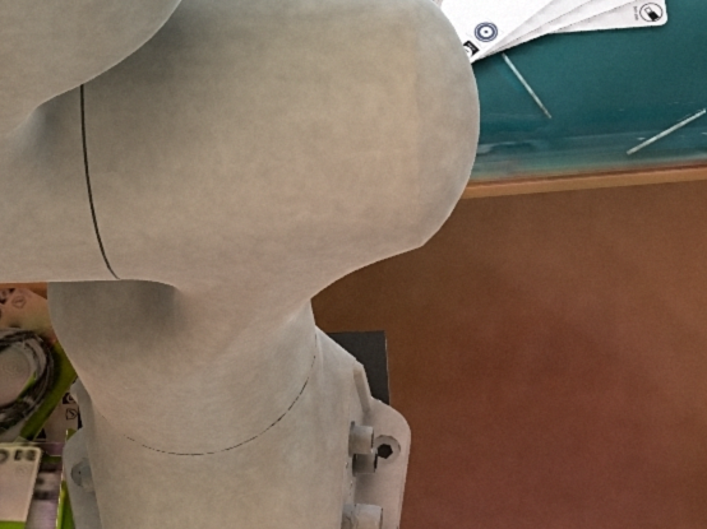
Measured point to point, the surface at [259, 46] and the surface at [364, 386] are 33 cm apart.
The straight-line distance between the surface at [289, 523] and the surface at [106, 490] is 9 cm.
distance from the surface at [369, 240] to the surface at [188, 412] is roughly 17 cm
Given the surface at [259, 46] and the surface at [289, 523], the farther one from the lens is the surface at [289, 523].
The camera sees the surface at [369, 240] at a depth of 56 cm.
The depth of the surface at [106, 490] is 78 cm.
